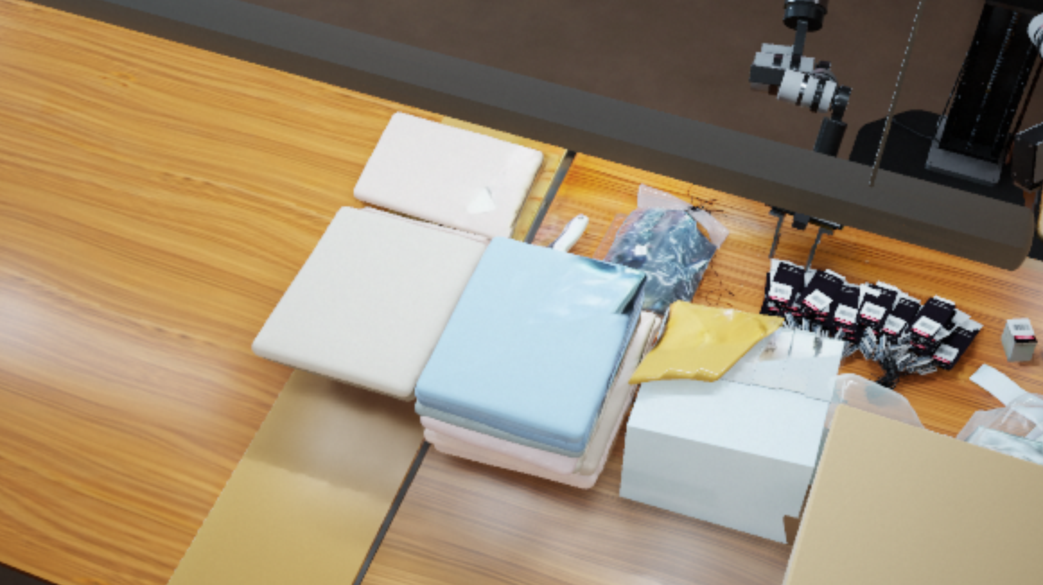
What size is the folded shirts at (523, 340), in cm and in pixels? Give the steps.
Physical size ≈ 26.6 cm
Endpoints: (450, 319), (617, 369)
Size in the image = √((617 − 450)² + (369 − 319)²) = 174 px
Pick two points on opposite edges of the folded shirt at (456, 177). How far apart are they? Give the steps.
Physical size ≈ 31.6 cm
Endpoints: (373, 153), (527, 198)
Size in the image = √((527 − 373)² + (198 − 153)²) = 160 px
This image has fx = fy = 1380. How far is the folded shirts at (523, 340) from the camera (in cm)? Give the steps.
Distance = focal length × physical size / size in the image = 1380 × 26.6 / 174 = 211.0 cm
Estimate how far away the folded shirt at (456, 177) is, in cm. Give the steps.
Distance = focal length × physical size / size in the image = 1380 × 31.6 / 160 = 272.6 cm
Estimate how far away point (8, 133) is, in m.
2.710
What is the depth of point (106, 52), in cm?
287.1
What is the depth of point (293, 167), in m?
2.650
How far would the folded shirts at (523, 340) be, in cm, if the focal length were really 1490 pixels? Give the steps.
Distance = focal length × physical size / size in the image = 1490 × 26.6 / 174 = 227.8 cm
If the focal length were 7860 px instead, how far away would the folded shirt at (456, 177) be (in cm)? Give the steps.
Distance = focal length × physical size / size in the image = 7860 × 31.6 / 160 = 1552.3 cm
